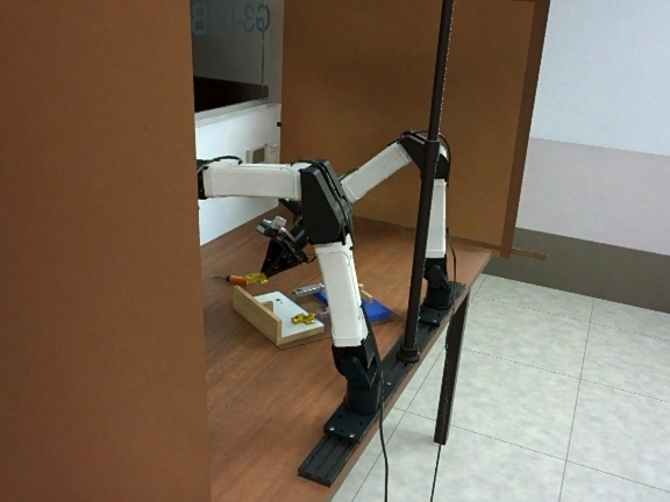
Q1. What's the distance to pixel (x=450, y=300) from the camera position, in metres? Return JSON.
A1. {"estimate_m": 1.663}

Q2. Would you say pixel (x=377, y=61) or pixel (x=28, y=300) is farther from the camera? Return JSON.
A2. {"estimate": "pixel (x=377, y=61)"}

Q3. Range to pixel (x=343, y=43), in metres? Return JSON.
A3. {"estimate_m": 2.090}

Q4. I'd like to know how much farther pixel (x=323, y=223) is than pixel (x=189, y=178) from where the camera is. Give it in metres. Return JSON.
A4. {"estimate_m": 0.565}

Q5. How far back from the lens is pixel (x=193, y=344), in metres? Return JSON.
A5. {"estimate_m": 0.553}

Q6. what's the real distance pixel (x=28, y=300) to pixel (x=189, y=178)
Give it in metres. Return JSON.
A6. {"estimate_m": 0.252}

Q7. How far is pixel (x=193, y=344) away from pixel (x=450, y=300), in metres? Return JSON.
A7. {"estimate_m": 1.187}

